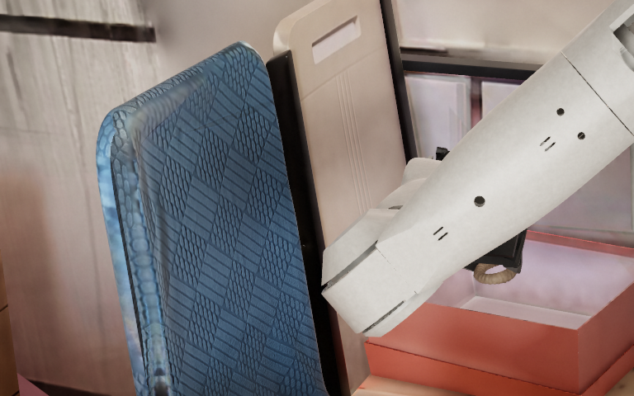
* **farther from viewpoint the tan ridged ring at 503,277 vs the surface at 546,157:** The tan ridged ring at 503,277
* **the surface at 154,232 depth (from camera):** 2.2 m
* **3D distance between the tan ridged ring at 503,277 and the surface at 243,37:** 0.7 m
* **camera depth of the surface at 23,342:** 3.3 m
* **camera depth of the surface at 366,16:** 2.7 m
